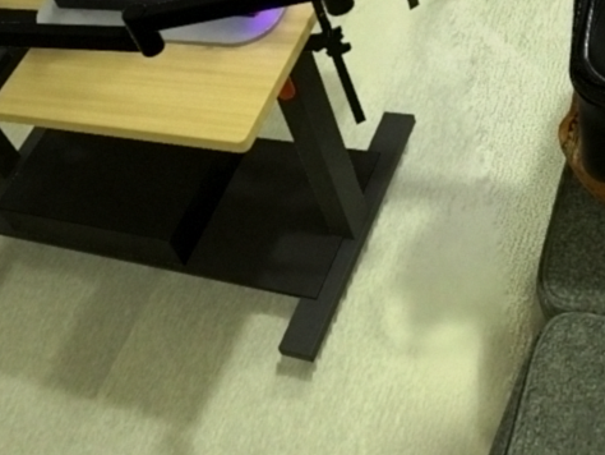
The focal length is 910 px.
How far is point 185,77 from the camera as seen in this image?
4.177 ft

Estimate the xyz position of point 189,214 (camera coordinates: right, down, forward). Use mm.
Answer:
(-237, -28, 1890)

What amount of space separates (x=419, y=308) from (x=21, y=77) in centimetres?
87.6

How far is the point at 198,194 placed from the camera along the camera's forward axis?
6.268 ft

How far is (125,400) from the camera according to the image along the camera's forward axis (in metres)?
1.87

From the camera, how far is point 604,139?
1052 millimetres

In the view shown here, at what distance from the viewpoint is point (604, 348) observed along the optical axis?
3.681 feet

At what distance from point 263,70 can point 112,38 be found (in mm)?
316

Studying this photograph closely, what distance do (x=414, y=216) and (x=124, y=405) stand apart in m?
0.73

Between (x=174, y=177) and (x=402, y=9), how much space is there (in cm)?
81.2

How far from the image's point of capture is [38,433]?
1.89m

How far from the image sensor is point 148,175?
6.453 ft

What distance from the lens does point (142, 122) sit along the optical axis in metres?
1.24

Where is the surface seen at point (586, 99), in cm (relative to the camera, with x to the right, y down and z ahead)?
(30.7, -13.9, 100.6)

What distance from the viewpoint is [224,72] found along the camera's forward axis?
4.123 feet

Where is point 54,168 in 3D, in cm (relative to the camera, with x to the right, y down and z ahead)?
(-57.3, -13.7, 206.9)

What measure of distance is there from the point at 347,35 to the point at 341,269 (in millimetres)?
806
